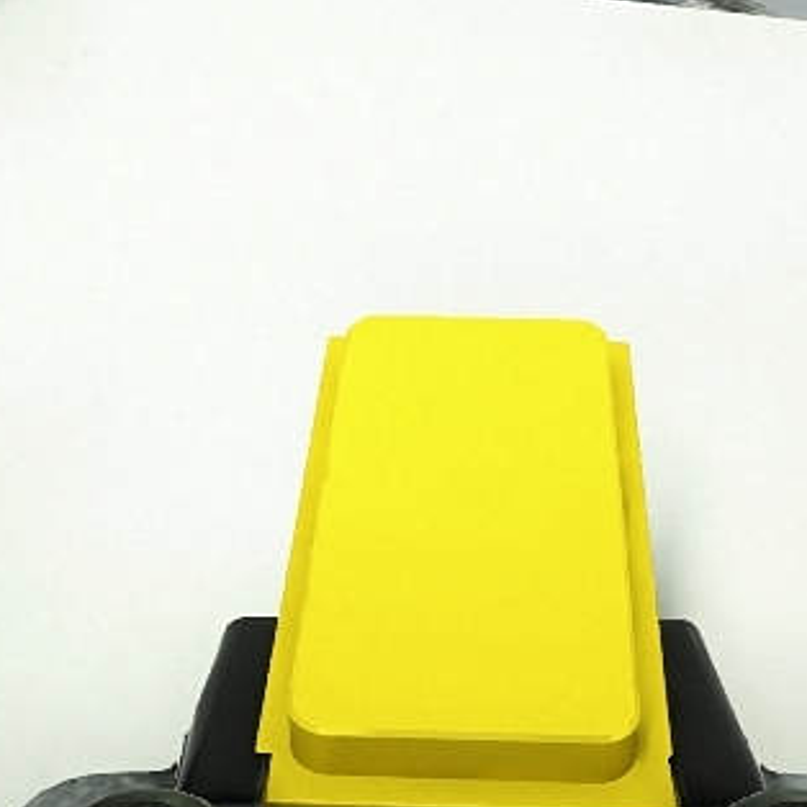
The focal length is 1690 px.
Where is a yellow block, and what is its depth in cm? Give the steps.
Position in the image: (515, 618)
Endpoints: (275, 642), (662, 653)
Apparent size = sqrt((662 - 275)^2 + (653 - 642)^2) = 387 px
Actual size: about 3.2 cm
Distance from the camera = focal length * actual size / apparent size = 1690 * 3.2 / 387 = 14.0 cm
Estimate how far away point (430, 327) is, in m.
0.173
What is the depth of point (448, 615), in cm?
13.6
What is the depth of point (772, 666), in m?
0.193
